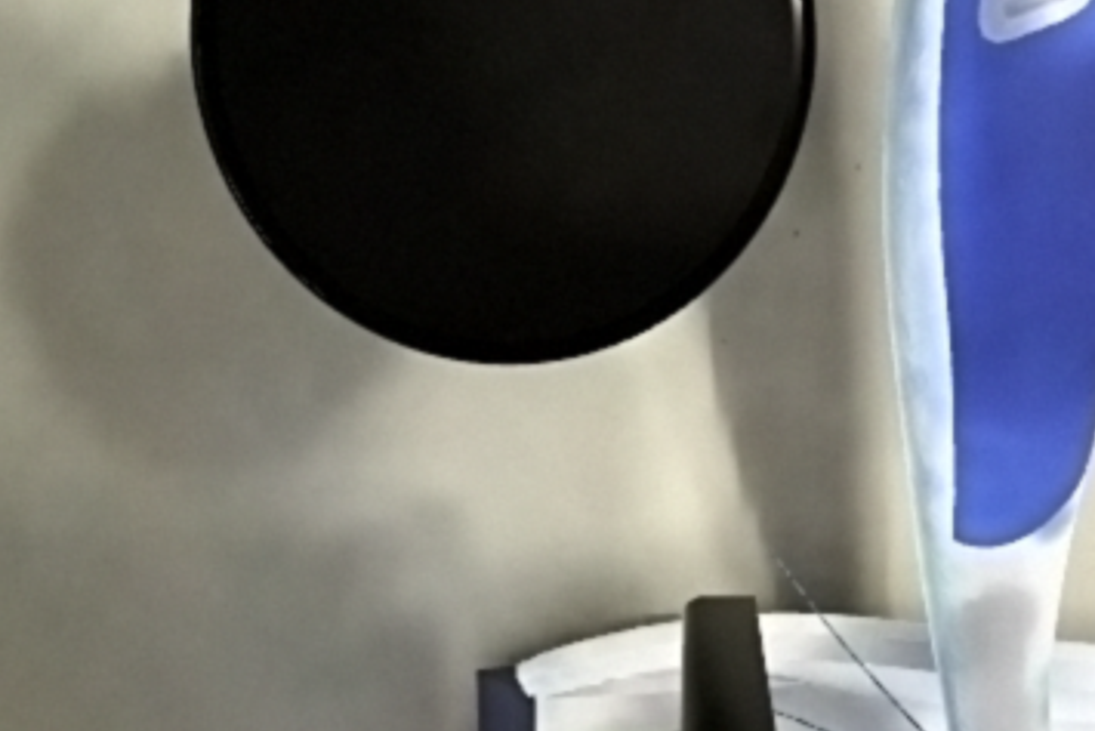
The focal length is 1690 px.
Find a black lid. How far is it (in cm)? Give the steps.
Position in the image: (535, 137)
Opposite edges: (188, 33), (817, 33)
Size in the image = 817 − 188 = 629 px
Physical size ≈ 4.9 cm
Depth = focal length × physical size / size in the image = 1690 × 4.9 / 629 = 13.2 cm
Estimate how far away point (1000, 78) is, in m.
0.173
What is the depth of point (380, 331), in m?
0.139
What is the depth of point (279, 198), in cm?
13.4
